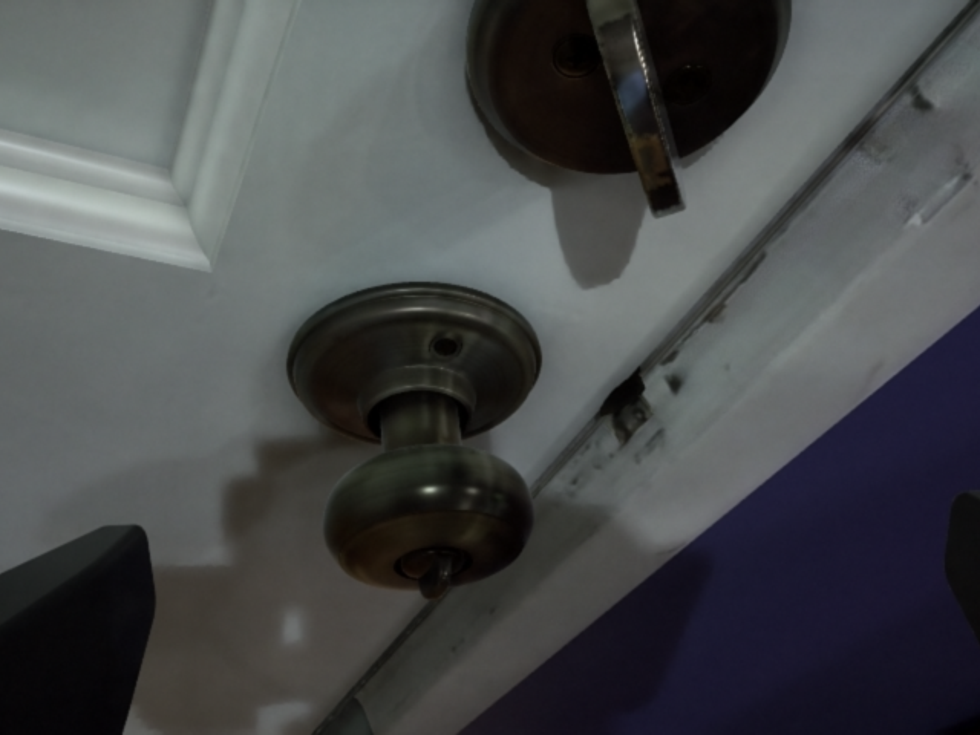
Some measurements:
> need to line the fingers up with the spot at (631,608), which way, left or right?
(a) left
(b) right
b
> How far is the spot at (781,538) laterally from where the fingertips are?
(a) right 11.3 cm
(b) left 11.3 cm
a
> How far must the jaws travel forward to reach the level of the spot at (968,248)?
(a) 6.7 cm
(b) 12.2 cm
b
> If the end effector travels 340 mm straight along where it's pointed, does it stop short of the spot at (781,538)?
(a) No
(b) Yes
a
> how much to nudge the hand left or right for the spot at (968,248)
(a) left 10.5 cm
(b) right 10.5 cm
b
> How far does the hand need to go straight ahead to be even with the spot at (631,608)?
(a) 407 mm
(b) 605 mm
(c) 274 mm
c
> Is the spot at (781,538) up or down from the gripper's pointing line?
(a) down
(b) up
a
